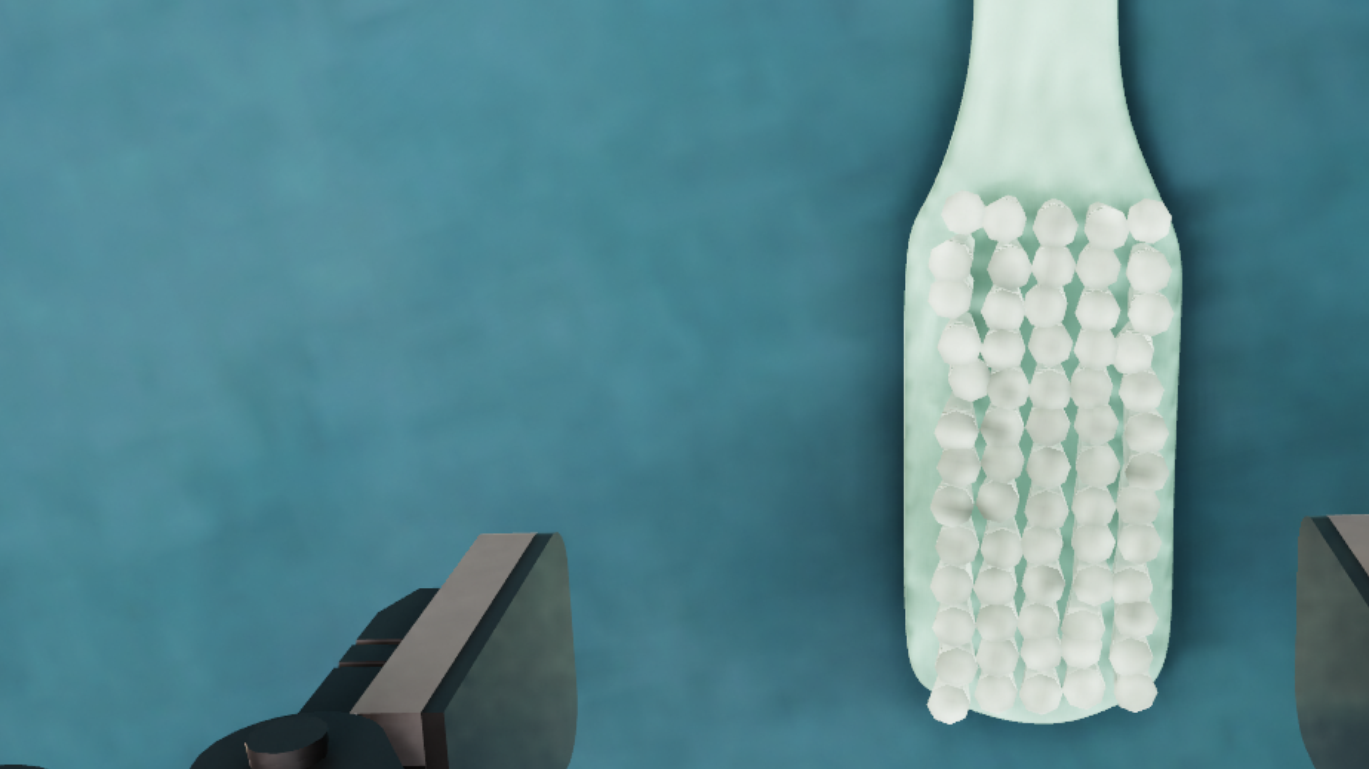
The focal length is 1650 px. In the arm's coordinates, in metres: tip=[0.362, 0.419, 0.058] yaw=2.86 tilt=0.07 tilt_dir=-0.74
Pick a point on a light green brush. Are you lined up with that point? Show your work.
Light green brush: at (1085, 587)
Going straight down, the gripper lands at: (955, 465)
Gap right in the image ≈ 0.016 m
Gap up in the image ≈ -0.015 m
Image right, in the arm's axes = (cos(yaw), sin(yaw)) = (cos(2.86), sin(2.86)) = (-0.961, 0.278)
Image up, in the arm's axes = (-sin(yaw), cos(yaw)) = (-0.278, -0.961)
Move = gap right × image right + gap up × image up = 0.016 × (-0.961, 0.278) + (-0.015) × (-0.278, -0.961) = (-0.011, 0.019) m
Target = tip + move = (0.362, 0.419) + (-0.011, 0.019) = (0.351, 0.438) m
Distance to move = √((-0.011)² + 0.019²) = 0.022 m
Lined up (within 0.02 m)? 0.022 ≥ 0.02, so no
